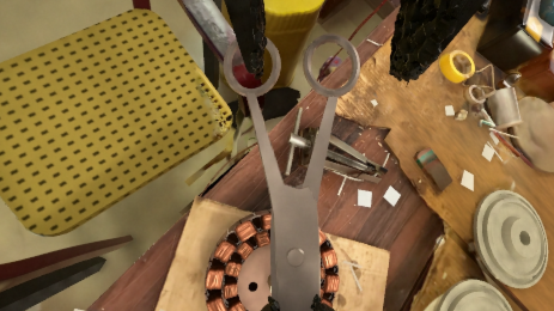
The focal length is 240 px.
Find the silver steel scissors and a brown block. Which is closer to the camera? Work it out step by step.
Silver steel scissors: pixel (297, 297), depth ≈ 8.8 cm
Brown block: pixel (436, 171), depth ≈ 33.2 cm
Compare the depths: 8.8 < 33.2
Closer to the camera: silver steel scissors
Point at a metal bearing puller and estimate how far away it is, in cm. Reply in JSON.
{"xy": [348, 150], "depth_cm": 29.8}
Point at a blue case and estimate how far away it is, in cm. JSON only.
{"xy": [552, 14], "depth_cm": 35.9}
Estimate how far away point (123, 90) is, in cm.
53.6
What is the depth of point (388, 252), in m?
0.301
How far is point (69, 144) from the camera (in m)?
0.489
